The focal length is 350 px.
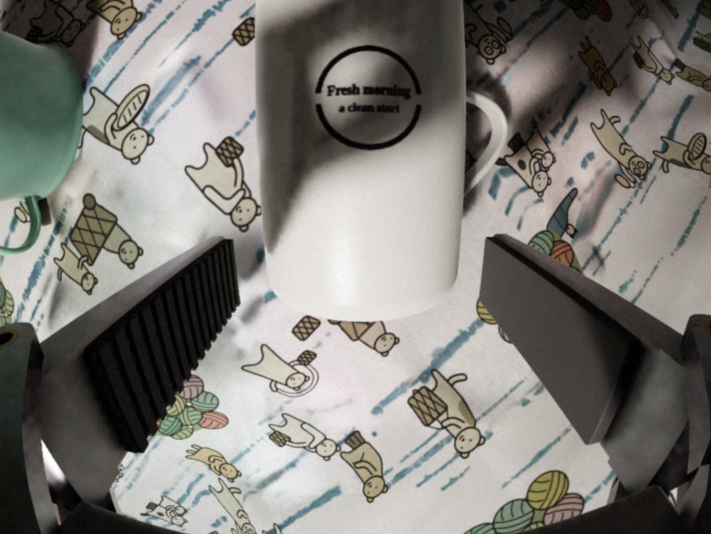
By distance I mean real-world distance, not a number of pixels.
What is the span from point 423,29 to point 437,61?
0.035 feet

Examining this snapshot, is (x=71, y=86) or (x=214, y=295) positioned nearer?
(x=214, y=295)

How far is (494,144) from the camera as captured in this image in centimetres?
15.0

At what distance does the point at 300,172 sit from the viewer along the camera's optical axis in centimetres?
9.7

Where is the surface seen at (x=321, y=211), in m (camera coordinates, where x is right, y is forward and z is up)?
(-0.010, 0.099, 0.016)

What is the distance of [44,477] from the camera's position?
0.052 ft

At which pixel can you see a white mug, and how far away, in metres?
(386,74), 0.085 metres

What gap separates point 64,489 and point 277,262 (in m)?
0.09

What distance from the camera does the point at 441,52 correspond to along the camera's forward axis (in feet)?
0.29

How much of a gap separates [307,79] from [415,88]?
3.0 cm

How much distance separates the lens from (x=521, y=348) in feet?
0.24

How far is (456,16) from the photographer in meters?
0.09

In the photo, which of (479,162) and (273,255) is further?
(479,162)

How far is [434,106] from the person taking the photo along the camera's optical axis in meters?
0.09

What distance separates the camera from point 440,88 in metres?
0.09

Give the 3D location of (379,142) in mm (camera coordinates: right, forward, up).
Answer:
(7, 91, 34)

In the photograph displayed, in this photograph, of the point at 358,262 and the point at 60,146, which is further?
the point at 60,146
